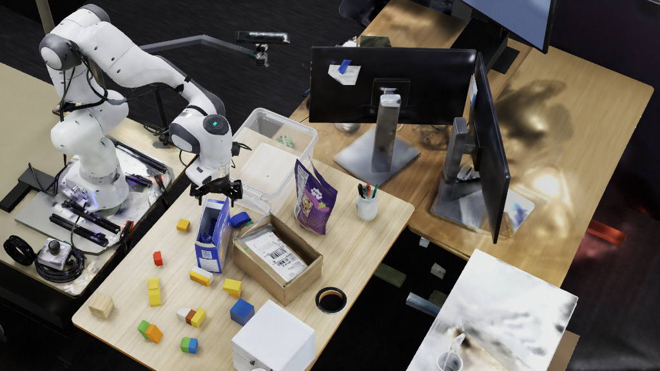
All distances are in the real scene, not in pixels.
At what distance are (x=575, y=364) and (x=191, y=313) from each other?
168.4 centimetres

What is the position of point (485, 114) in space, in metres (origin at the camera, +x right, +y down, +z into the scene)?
(0.483, -0.222, 2.821)

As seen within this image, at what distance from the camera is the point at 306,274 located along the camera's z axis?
8.716 feet

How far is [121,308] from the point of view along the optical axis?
266.9 centimetres

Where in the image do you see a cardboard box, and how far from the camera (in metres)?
[258,256], 2.678 metres

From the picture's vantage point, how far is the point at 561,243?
9.821 feet

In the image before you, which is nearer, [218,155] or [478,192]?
[218,155]

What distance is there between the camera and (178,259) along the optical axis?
9.128 ft

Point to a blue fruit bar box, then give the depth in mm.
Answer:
[207,257], 2684 mm

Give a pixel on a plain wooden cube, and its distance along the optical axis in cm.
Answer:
(102,306), 261.2 cm

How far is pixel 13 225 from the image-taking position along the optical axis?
2914mm

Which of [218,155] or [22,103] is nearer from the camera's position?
[218,155]

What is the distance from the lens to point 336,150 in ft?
10.687

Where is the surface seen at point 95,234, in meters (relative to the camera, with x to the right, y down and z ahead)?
(-0.740, 0.156, 2.863)

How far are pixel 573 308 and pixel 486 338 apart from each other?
0.938 feet

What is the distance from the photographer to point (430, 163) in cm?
323.1

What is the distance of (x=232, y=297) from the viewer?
2703 millimetres

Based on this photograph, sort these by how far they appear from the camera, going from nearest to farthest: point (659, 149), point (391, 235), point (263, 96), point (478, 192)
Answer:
point (391, 235), point (478, 192), point (659, 149), point (263, 96)

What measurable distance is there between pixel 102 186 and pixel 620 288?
2182 mm

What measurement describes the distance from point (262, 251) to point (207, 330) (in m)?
0.280
